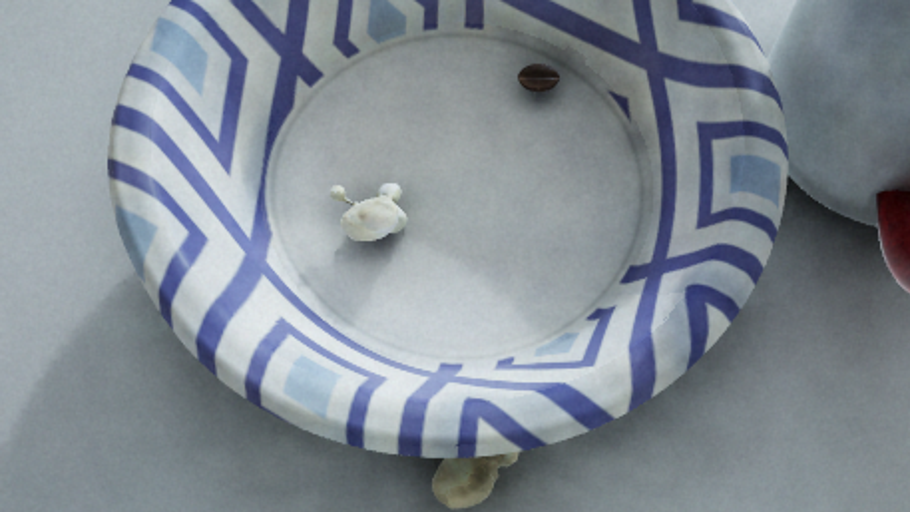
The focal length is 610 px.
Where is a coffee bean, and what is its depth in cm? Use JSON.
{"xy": [534, 72], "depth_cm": 17.4}
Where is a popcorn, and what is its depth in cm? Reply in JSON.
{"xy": [375, 216], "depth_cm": 15.4}
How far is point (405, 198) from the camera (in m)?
0.169
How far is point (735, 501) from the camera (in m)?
0.147
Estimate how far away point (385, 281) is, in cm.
16.2
